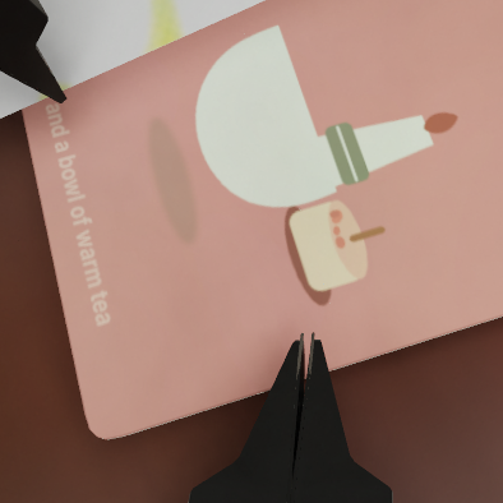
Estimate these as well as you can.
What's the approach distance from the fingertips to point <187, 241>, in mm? About 40 mm.
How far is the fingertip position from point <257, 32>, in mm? About 87 mm.
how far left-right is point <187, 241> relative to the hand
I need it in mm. 28 mm left.
